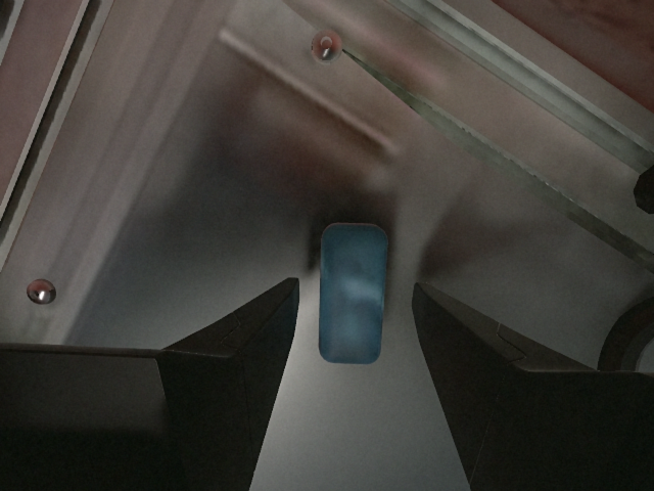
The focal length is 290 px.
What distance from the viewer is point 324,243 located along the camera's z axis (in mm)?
101

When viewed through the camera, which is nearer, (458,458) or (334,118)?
(334,118)

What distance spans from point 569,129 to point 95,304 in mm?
205

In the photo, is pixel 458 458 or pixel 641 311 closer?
pixel 641 311

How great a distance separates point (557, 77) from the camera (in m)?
0.108

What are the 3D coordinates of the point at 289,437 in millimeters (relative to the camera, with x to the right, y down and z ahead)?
(-17, 88, 133)

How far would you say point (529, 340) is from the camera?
0.212ft

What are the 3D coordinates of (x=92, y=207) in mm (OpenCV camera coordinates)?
(-95, -16, 118)

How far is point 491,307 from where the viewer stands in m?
0.119

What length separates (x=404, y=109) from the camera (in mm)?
108

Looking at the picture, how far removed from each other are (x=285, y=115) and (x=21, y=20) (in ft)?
0.350

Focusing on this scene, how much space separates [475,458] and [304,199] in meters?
0.093

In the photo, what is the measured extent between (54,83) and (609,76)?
0.693 ft

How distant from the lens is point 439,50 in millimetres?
108

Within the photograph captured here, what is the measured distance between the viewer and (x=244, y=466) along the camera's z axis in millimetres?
65

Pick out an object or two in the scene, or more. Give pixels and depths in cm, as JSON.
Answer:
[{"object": "blue rounded block", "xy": [356, 309], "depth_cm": 10.2}]

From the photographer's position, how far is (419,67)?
0.358 ft

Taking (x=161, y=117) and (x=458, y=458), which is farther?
(x=458, y=458)
